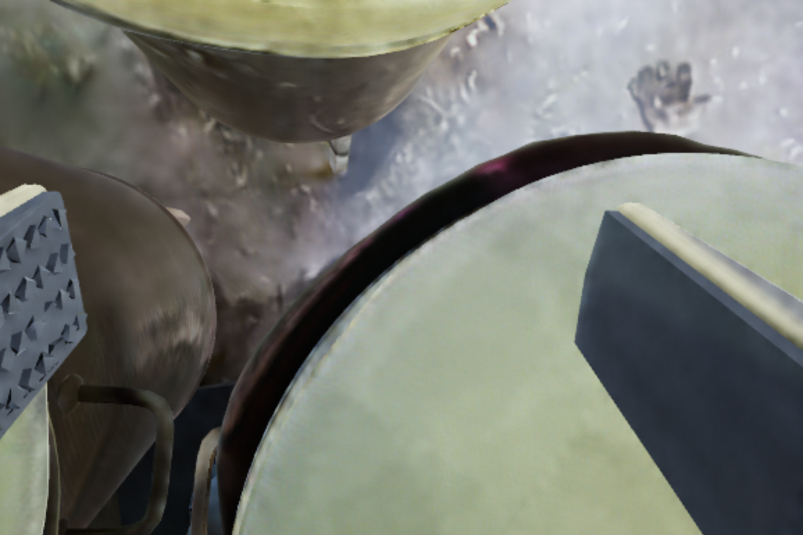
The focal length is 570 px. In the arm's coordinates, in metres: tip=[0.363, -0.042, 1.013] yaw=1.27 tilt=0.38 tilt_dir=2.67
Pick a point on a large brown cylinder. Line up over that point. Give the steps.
Large brown cylinder: pixel (275, 417)
Where the gripper would land: (309, 240)
Gap right in the picture ≈ -0.017 m
Gap up in the picture ≈ -0.068 m
Picture right, in the arm's axes = (cos(yaw), sin(yaw)) = (cos(1.27), sin(1.27)) = (0.296, 0.955)
Picture up, in the arm's axes = (-sin(yaw), cos(yaw)) = (-0.955, 0.296)
Move = gap right * picture right + gap up * picture up = -0.017 * (0.296, 0.955) + (-0.068) * (-0.955, 0.296) = (0.060, -0.036) m
Goal = tip + move = (0.363, -0.042) + (0.060, -0.036) = (0.423, -0.078) m
Length of the move = sqrt(0.060^2 + (-0.036)^2) = 0.070 m
Already lined up (within 0.02 m)? 0.070 >= 0.02, so no
